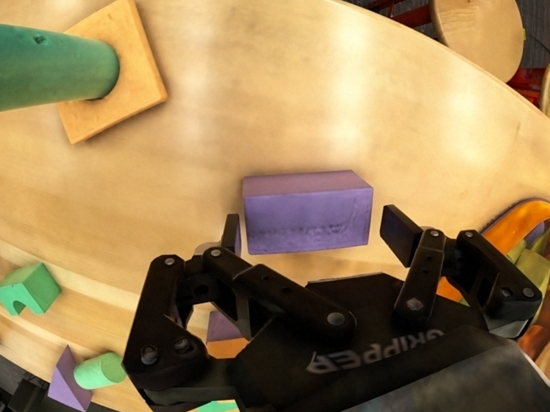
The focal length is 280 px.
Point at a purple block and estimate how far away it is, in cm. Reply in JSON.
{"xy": [325, 199], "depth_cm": 15.1}
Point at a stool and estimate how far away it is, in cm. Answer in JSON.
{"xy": [467, 3], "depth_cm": 40.6}
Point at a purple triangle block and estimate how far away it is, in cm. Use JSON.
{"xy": [65, 390], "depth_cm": 22.8}
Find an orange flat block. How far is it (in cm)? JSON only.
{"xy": [133, 43], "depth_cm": 14.3}
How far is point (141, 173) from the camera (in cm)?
18.3
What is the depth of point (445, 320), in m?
0.064
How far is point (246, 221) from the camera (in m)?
0.155
